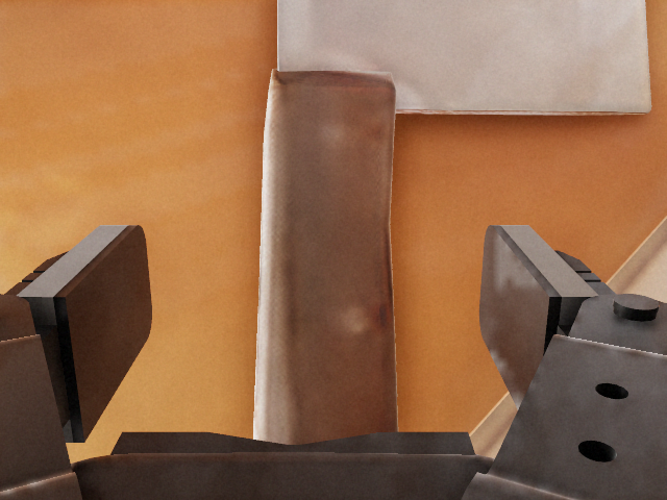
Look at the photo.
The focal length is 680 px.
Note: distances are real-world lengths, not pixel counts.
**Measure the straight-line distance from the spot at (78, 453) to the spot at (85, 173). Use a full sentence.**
The spot at (78, 453) and the spot at (85, 173) sit about 0.074 metres from each other.

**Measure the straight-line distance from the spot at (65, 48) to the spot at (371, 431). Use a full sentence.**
The spot at (65, 48) and the spot at (371, 431) sit about 0.134 metres from each other.

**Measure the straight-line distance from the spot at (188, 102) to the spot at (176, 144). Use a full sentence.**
The spot at (188, 102) and the spot at (176, 144) sit about 0.012 metres from each other.

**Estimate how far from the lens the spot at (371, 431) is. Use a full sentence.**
The range from the camera to the spot at (371, 431) is 0.152 metres.

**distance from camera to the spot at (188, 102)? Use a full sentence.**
The spot at (188, 102) sits 0.189 metres from the camera.

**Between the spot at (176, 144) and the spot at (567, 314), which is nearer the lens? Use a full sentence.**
For the spot at (567, 314) versus the spot at (176, 144), closer to the camera is the spot at (567, 314).

